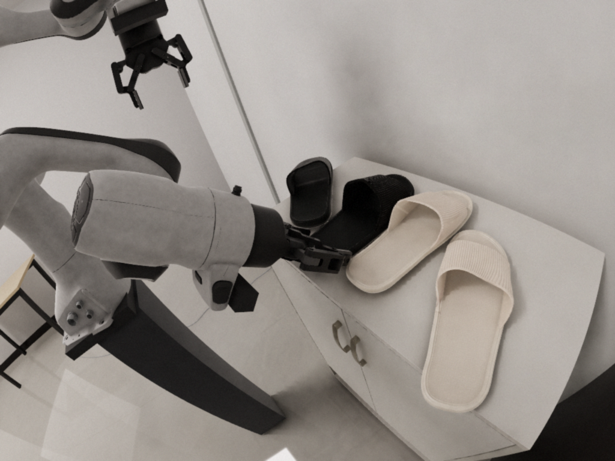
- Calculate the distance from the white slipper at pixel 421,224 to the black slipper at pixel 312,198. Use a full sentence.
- A string stretched from the white slipper at pixel 421,224 to the black slipper at pixel 312,198 would measure 229 mm.
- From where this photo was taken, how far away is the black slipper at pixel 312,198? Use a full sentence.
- The image puts the black slipper at pixel 312,198 at a depth of 548 mm.
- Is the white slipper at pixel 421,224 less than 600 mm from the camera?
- yes
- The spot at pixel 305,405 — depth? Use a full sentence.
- From the lens, the spot at pixel 305,405 is about 1018 mm away.
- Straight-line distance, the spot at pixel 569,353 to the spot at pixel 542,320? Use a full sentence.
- From the spot at pixel 569,353 to the spot at pixel 542,320 it is 57 mm.
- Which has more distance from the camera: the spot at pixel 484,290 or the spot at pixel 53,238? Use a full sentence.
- As for the spot at pixel 53,238 and the spot at pixel 484,290, the farther away is the spot at pixel 53,238.
